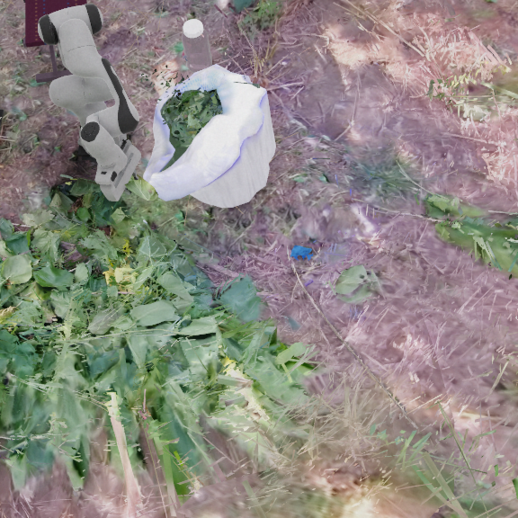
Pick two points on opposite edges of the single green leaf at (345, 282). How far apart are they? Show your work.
Physical size ≈ 12.9 cm
Endpoints: (336, 291), (363, 266)
Size in pixels = √((363 − 336)² + (291 − 266)²) = 37 px
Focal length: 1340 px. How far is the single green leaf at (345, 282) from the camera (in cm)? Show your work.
Distance from the camera = focal length × physical size ÷ size in pixels = 1340 × 12.9 ÷ 37 = 467.2 cm
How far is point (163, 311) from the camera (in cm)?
446.0
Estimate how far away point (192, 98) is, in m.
4.586
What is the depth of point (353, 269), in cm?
460.2
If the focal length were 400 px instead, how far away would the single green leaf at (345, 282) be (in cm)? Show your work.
Distance from the camera = focal length × physical size ÷ size in pixels = 400 × 12.9 ÷ 37 = 139.5 cm
